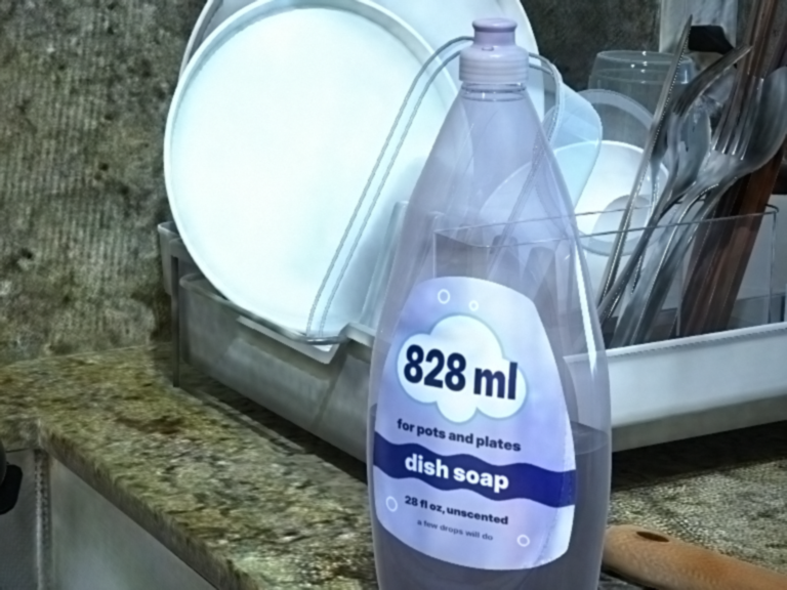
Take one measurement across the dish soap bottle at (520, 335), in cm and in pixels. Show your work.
Physical size: about 10.4 cm
Opposite edges: (375, 335), (602, 335)
Size in the image = 602 - 375 = 227 px
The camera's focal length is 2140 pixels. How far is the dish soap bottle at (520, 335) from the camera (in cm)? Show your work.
Depth = focal length * physical size / size in the image = 2140 * 10.4 / 227 = 98.0 cm
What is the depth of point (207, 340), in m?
1.319
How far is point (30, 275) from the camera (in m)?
1.403
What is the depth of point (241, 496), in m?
1.157
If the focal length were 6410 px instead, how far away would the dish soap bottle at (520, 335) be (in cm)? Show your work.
Depth = focal length * physical size / size in the image = 6410 * 10.4 / 227 = 293.7 cm
